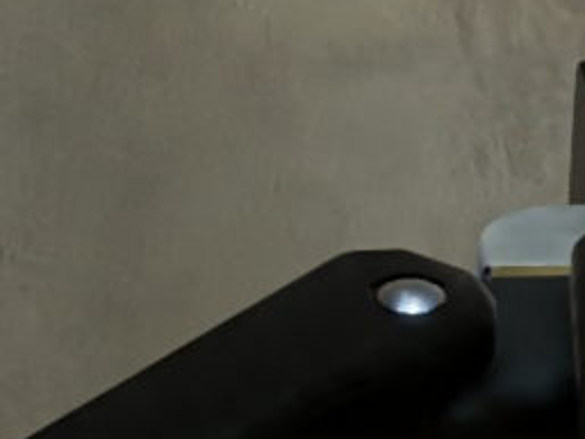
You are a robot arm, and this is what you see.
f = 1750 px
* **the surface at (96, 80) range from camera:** 0.312 meters.
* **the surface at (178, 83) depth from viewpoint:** 0.309 meters.
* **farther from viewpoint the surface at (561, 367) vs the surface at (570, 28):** The surface at (570, 28).
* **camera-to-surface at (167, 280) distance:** 0.333 meters.
